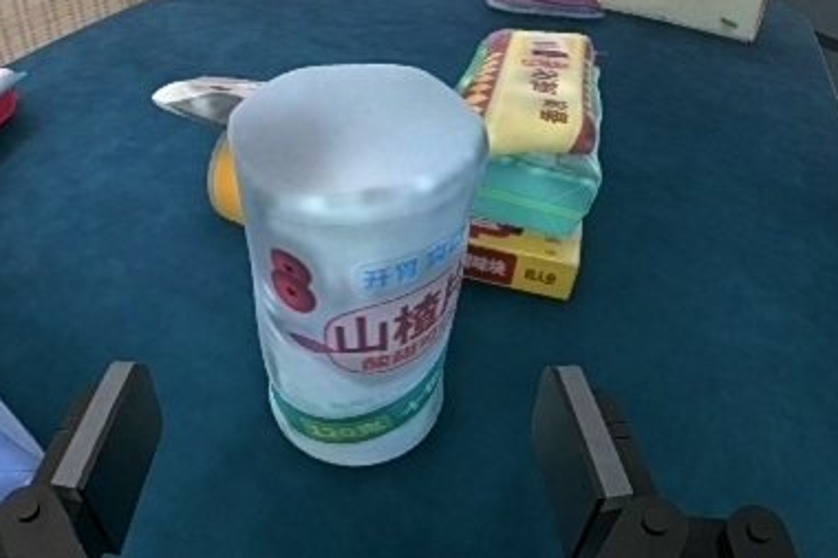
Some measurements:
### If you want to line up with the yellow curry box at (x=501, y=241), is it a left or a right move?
right

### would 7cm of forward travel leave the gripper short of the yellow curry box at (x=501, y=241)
yes

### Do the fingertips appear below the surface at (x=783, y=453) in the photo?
no

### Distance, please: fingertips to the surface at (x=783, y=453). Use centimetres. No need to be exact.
19cm

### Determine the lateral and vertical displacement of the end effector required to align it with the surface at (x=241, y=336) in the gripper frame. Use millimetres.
left by 48mm and down by 60mm

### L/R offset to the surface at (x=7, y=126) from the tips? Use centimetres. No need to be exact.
left by 27cm

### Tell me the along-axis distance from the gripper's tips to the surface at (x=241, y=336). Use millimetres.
93mm

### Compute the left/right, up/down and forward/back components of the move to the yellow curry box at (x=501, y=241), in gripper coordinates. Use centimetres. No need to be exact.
right by 6cm, down by 3cm and forward by 12cm

